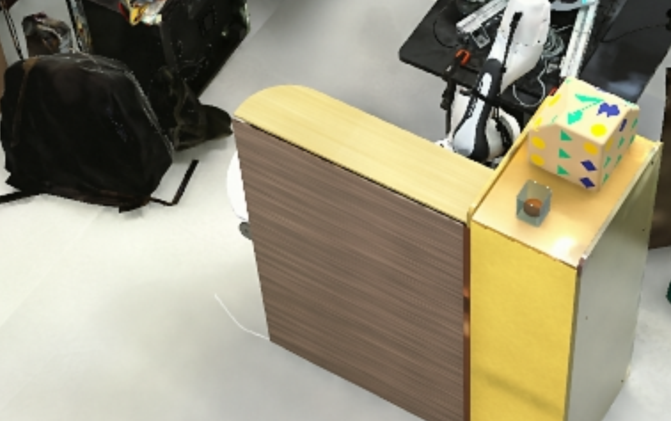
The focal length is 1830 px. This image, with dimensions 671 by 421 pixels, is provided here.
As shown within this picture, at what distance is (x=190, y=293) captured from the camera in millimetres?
5151

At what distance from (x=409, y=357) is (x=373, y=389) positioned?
0.29 m

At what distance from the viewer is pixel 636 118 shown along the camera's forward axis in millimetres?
4020

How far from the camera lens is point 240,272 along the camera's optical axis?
17.007 feet

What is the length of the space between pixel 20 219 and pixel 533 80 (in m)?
1.64

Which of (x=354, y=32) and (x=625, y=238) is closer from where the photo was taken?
(x=625, y=238)

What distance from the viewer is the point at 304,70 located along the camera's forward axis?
5.61 m

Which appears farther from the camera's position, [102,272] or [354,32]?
[354,32]

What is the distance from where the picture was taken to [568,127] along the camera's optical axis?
154.09 inches

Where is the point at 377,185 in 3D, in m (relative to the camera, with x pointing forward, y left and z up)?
(4.118, -0.093, 0.056)

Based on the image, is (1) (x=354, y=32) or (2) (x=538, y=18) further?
(1) (x=354, y=32)

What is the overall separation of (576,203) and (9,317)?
6.088ft

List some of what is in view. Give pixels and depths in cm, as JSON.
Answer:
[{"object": "transparent container", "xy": [545, 194], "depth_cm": 397.3}, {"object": "beige patterned block", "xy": [595, 137], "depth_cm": 389.4}, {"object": "black bag", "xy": [91, 139], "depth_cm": 515.2}]

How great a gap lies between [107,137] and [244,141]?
931 millimetres

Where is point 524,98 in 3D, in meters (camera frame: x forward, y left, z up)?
(4.584, -0.471, 0.278)

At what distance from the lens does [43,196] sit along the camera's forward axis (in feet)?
17.67

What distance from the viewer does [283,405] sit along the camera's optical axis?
16.146 feet

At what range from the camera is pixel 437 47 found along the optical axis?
470.0 cm
